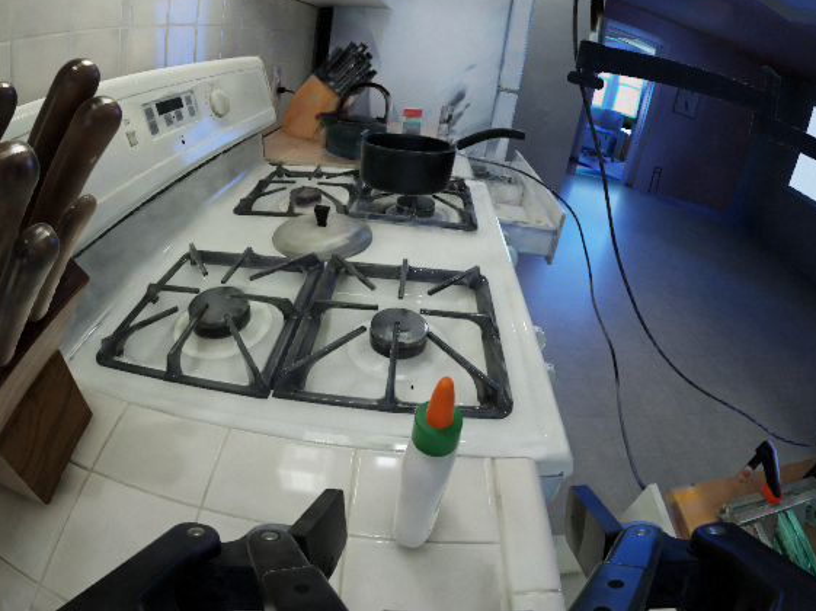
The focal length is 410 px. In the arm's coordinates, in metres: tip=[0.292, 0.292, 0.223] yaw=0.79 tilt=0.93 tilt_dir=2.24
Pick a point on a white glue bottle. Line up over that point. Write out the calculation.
White glue bottle: pixel (413, 502)
Where the gripper would land: (417, 603)
Error right in the picture ≈ -0.011 m
Error up in the picture ≈ 0.041 m
Picture right, in the arm's axes = (cos(yaw), sin(yaw)) = (cos(0.79), sin(0.79)) = (0.704, 0.710)
Picture up, in the arm's axes = (-sin(yaw), cos(yaw)) = (-0.710, 0.704)
Move = error right · picture right + error up · picture up = -0.011 · (0.704, 0.710) + 0.041 · (-0.710, 0.704) = (-0.037, 0.021) m
Target = tip + move = (0.292, 0.292) + (-0.037, 0.021) = (0.255, 0.313) m
Length of the move = √((-0.037)² + 0.021²) = 0.043 m
Lined up to begin with (within 0.02 m)? 0.043 ≥ 0.02, so no
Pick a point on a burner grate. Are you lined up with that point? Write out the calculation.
Burner grate: pixel (312, 320)
Where the gripper would land: (417, 603)
Error right in the picture ≈ -0.138 m
Error up in the picture ≈ 0.290 m
Picture right, in the arm's axes = (cos(yaw), sin(yaw)) = (cos(0.79), sin(0.79)) = (0.704, 0.710)
Picture up, in the arm's axes = (-sin(yaw), cos(yaw)) = (-0.710, 0.704)
Move = error right · picture right + error up · picture up = -0.138 · (0.704, 0.710) + 0.290 · (-0.710, 0.704) = (-0.303, 0.106) m
Target = tip + move = (0.292, 0.292) + (-0.303, 0.106) = (-0.011, 0.398) m
Length of the move = √((-0.303)² + 0.106²) = 0.321 m
Lined up (within 0.02 m)? 0.321 ≥ 0.02, so no
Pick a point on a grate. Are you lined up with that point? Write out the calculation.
Grate: pixel (120, 336)
Where the gripper would land: (417, 603)
Error right in the picture ≈ -0.344 m
Error up in the picture ≈ 0.193 m
Picture right, in the arm's axes = (cos(yaw), sin(yaw)) = (cos(0.79), sin(0.79)) = (0.704, 0.710)
Picture up, in the arm's axes = (-sin(yaw), cos(yaw)) = (-0.710, 0.704)
Move = error right · picture right + error up · picture up = -0.344 · (0.704, 0.710) + 0.193 · (-0.710, 0.704) = (-0.379, -0.108) m
Target = tip + move = (0.292, 0.292) + (-0.379, -0.108) = (-0.087, 0.184) m
Length of the move = √((-0.379)² + (-0.108)²) = 0.394 m
Lined up (within 0.02 m)? 0.394 ≥ 0.02, so no
